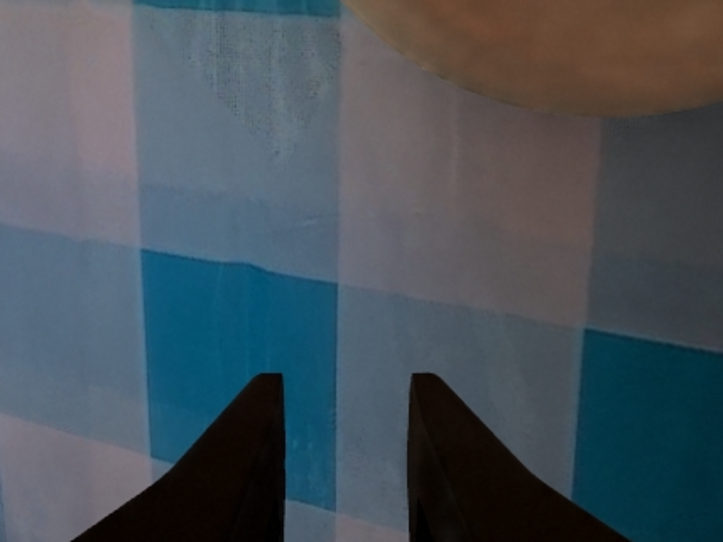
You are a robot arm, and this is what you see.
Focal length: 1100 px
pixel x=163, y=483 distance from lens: 88 mm
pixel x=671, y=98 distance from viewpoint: 150 mm
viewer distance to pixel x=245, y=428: 102 mm
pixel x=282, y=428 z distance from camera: 123 mm
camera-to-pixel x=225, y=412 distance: 107 mm
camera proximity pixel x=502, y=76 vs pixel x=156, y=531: pixel x=156, y=531
